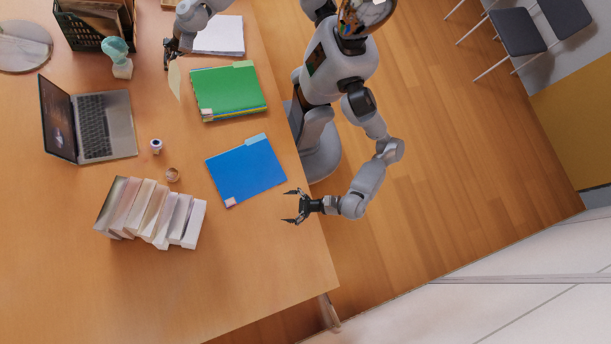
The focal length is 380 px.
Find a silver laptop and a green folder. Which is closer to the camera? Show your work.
Silver laptop: at (113, 130), depth ≈ 156.6 cm
Green folder: at (228, 86), depth ≈ 178.3 cm
Comparison: 156.6 < 178.3
Closer to the camera: silver laptop
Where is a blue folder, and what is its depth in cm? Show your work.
Location: (245, 169)
Edge pixels: (215, 184), (275, 155)
Apparent size = √((275 − 215)² + (184 − 155)²) = 67 px
Real size ≈ 29.5 cm
Distance from the camera = focal length × real size / apparent size = 380 × 29.5 / 67 = 167.3 cm
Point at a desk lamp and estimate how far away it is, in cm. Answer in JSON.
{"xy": [34, 40], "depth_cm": 159.1}
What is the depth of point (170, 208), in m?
1.311
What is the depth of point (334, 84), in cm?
141.5
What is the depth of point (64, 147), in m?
1.414
